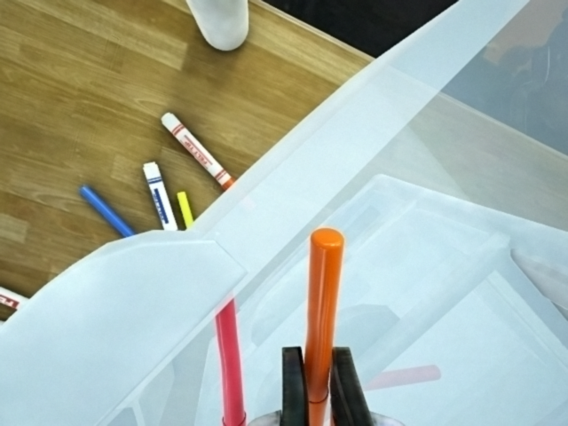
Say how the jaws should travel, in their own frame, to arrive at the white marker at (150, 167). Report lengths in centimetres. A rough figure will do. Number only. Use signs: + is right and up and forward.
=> (-16, +5, +22)
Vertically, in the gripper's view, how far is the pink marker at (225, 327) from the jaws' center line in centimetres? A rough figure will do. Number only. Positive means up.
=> +1
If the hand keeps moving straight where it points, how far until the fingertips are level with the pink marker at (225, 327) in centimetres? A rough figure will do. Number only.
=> 1
